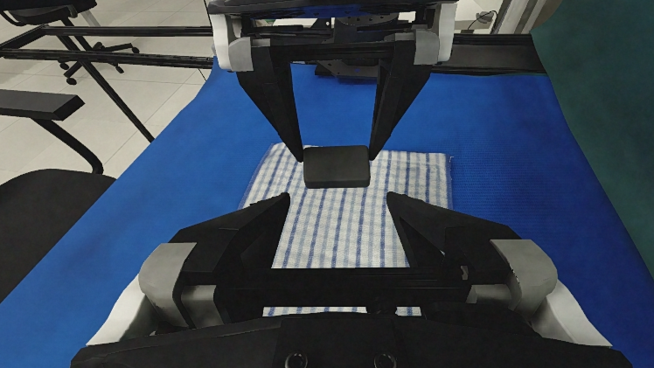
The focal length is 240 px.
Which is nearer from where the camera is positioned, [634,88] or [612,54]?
[634,88]

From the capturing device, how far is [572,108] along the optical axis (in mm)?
388

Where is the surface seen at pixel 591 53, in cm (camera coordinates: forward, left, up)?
(39.7, -44.0, 21.7)

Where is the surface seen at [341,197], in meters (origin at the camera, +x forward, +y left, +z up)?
(0.324, -0.019, -0.018)

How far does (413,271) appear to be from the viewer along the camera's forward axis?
88 mm

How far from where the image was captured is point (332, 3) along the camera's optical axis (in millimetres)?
128

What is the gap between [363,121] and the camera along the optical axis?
16.47 inches

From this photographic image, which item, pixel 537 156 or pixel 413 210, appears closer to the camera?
pixel 413 210

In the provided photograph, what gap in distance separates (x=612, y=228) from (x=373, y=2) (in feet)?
1.220

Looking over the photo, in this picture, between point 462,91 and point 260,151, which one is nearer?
point 260,151

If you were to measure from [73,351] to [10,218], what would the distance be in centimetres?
73.3

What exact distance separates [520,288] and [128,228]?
402 millimetres

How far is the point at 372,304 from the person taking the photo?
74 millimetres

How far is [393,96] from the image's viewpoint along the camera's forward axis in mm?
160

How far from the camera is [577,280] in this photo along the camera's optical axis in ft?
0.814

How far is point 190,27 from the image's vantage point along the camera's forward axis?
2.220 feet

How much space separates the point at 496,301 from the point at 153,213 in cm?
38.3
